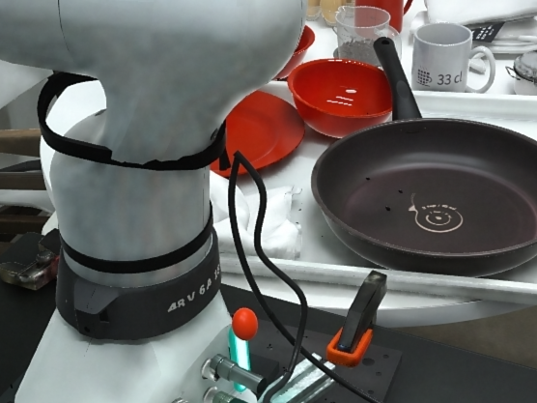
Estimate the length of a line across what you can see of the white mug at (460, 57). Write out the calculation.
Physical size ≈ 11.4 cm
Edge pixels: (412, 55), (494, 59)
Apparent size = √((494 - 412)² + (59 - 55)²) = 82 px
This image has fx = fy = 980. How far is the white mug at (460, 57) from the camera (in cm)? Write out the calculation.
Depth = focal length × physical size / apparent size = 980 × 11.4 / 82 = 136.2 cm
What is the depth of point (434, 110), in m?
1.408
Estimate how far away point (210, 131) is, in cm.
62.9
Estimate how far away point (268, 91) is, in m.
1.448
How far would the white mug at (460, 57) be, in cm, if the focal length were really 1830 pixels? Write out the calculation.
Depth = focal length × physical size / apparent size = 1830 × 11.4 / 82 = 254.4 cm
